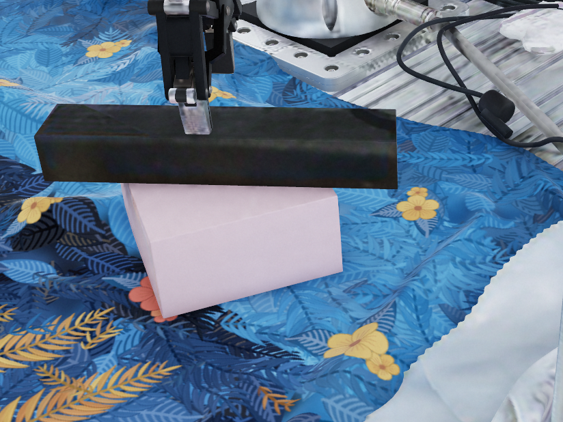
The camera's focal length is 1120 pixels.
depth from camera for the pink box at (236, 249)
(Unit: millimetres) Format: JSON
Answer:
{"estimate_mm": 833}
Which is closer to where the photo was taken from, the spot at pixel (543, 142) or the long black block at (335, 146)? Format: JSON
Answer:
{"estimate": "long black block at (335, 146)"}
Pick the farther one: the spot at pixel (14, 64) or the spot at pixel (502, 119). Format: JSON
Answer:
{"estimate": "spot at pixel (14, 64)"}
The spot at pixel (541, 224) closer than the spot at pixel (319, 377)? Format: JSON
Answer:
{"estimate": false}
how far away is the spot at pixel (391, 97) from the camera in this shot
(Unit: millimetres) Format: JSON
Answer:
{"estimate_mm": 1099}
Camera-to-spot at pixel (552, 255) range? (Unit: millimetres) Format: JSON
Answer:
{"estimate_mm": 819}
